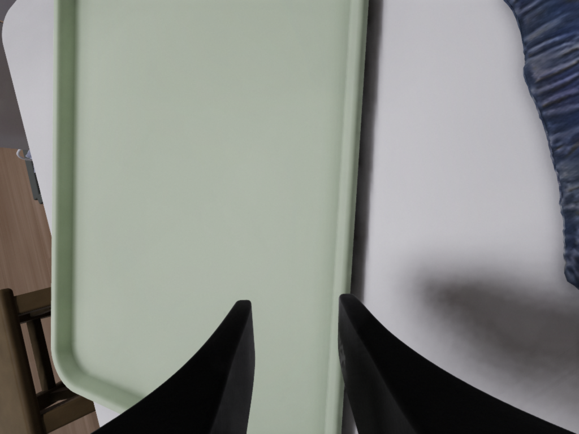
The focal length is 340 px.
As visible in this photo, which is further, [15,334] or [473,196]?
[15,334]

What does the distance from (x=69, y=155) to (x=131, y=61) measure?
3.88 inches

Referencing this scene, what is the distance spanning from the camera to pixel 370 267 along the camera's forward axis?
0.190 metres

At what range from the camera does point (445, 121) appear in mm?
171

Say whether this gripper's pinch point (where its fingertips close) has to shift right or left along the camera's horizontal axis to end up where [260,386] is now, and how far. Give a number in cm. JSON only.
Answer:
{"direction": "left", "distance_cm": 2.0}

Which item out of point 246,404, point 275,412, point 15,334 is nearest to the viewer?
point 246,404

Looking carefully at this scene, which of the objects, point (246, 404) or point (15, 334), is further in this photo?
point (15, 334)

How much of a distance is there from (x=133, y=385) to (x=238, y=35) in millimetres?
275

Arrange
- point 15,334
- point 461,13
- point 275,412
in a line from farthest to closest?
point 15,334
point 275,412
point 461,13

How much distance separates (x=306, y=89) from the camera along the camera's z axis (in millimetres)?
200

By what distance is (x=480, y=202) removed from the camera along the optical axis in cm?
16.6

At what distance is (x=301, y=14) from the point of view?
0.657ft

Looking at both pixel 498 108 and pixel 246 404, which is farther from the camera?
pixel 498 108

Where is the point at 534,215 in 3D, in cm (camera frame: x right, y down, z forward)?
(11.3, -0.1, 15.6)

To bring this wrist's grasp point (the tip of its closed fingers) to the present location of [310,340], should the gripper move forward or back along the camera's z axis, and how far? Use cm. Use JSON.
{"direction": "forward", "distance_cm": 9.2}

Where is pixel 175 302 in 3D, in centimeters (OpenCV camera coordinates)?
(-8.5, 6.4, 25.1)

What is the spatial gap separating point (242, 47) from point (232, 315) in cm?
18.5

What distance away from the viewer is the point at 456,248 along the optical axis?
171mm

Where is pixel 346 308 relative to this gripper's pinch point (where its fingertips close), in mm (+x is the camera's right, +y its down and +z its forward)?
(15, -10, -16)

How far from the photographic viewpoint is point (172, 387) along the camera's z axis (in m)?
0.064

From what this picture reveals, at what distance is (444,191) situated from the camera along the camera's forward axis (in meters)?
0.172

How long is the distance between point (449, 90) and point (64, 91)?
11.61 inches

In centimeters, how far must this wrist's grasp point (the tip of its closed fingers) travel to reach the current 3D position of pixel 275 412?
13.8

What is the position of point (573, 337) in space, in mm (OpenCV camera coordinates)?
(127, 54, 152)

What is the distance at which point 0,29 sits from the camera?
0.397 meters

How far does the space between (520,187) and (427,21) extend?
9.5 centimetres

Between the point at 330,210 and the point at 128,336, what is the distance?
20.0 cm
